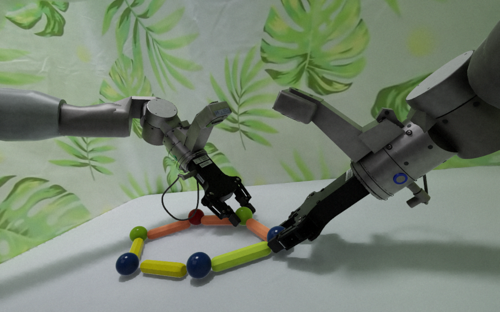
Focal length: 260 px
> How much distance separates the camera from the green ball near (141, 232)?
around 51.2 cm
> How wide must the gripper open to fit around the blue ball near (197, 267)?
around 3.3 cm
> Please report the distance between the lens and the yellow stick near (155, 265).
around 38.5 cm
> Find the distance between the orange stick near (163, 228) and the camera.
around 52.5 cm
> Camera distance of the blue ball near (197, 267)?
around 34.0 cm
